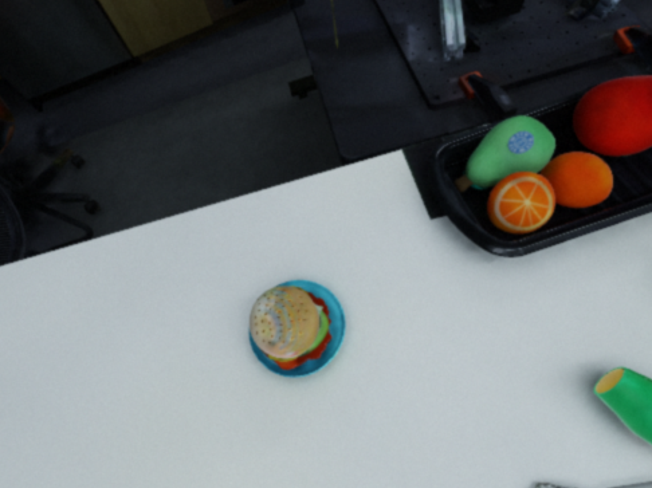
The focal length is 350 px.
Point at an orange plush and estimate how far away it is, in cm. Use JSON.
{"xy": [570, 177], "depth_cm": 33.2}
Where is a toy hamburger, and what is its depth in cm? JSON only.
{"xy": [291, 318], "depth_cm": 30.2}
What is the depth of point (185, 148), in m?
1.62
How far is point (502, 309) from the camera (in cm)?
33.6
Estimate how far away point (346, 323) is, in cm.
36.0
